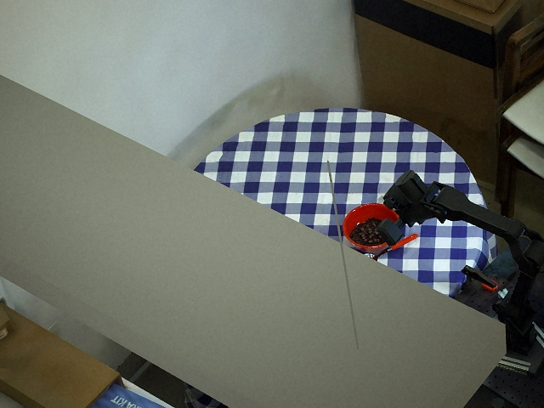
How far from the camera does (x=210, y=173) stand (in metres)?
5.162

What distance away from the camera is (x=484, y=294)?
184.41 inches

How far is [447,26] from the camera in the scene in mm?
5532

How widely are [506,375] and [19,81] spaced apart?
4.859 feet

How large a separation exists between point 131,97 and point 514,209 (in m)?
1.538

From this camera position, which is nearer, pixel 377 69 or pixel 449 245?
pixel 449 245

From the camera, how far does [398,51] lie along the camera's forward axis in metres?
5.778

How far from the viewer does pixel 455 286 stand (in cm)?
476.5

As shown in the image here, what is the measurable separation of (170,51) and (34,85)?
570 mm

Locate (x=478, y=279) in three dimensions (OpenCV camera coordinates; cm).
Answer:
(55.7, 20.2, 470.1)

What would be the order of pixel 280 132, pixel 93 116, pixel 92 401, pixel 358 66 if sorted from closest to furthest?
pixel 92 401, pixel 93 116, pixel 280 132, pixel 358 66

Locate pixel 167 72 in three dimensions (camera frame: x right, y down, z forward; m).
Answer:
(-0.305, -0.385, 5.120)

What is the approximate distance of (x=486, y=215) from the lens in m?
4.223

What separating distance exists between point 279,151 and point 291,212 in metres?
0.249

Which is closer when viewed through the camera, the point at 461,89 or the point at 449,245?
the point at 449,245

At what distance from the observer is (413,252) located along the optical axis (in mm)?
4866

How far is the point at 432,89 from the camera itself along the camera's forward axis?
5799 mm
